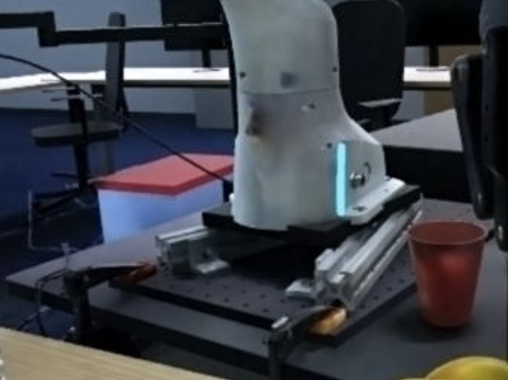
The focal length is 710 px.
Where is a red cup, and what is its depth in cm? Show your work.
Position in the image: (442, 288)
Edges: (446, 220), (446, 327)
Apparent size = 327 - 220 = 107 px
Real size ≈ 10.3 cm
Depth = focal length * real size / apparent size = 710 * 10.3 / 107 = 68.3 cm
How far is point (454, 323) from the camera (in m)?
0.650
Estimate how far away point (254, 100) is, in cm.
72.8
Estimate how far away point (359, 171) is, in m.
0.792
